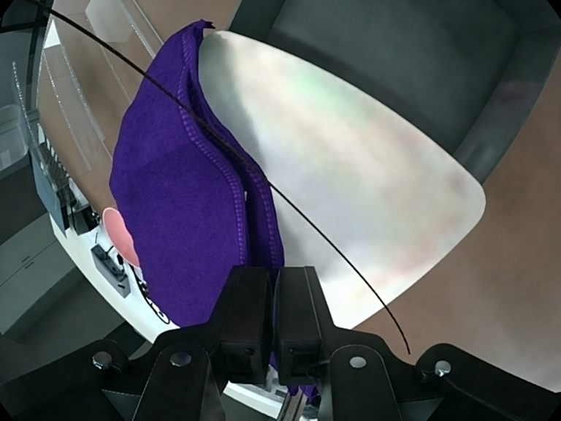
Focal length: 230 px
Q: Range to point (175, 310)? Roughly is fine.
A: 6 in
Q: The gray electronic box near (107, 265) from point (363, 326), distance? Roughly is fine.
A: 28 in
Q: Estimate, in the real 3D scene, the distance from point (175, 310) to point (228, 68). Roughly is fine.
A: 6 in
